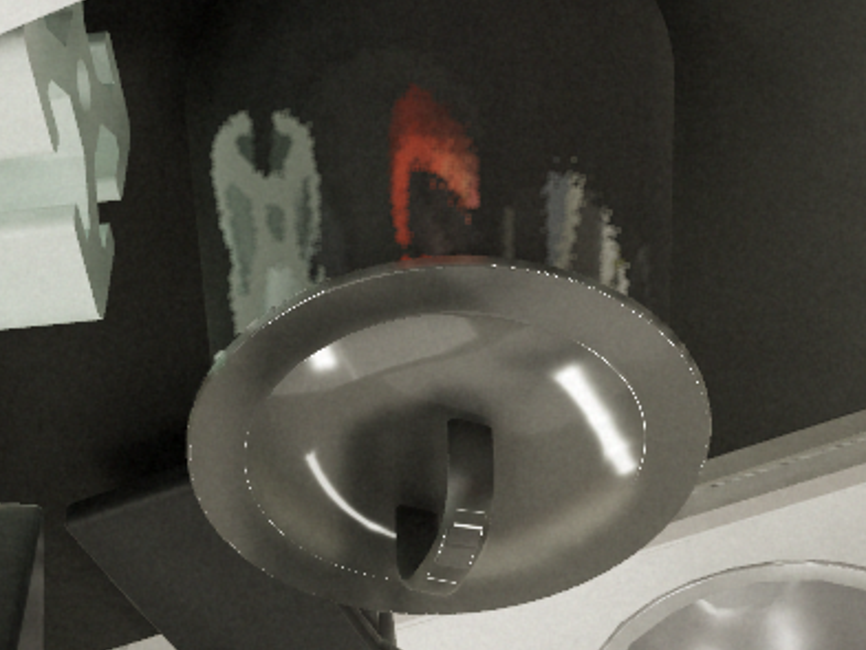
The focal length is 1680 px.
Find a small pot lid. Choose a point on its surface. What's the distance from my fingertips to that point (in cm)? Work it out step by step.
Where the fingertips would meet: at (480, 552), depth ≈ 17.1 cm
Small pot lid: at (406, 404), depth ≈ 16.9 cm
Forward = object depth − fingertip depth = 16.9 − 17.1 = -0.2 cm
Right of the fingertips ≈ -0.8 cm
Down from the fingertips ≈ -1.5 cm
Straight-line distance = √(forward² + right² + down²) = √((-0.2)² + (-0.8)² + (-1.5)²) = 1.7 cm
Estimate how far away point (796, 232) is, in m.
0.242
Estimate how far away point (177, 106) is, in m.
0.232
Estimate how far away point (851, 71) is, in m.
0.223
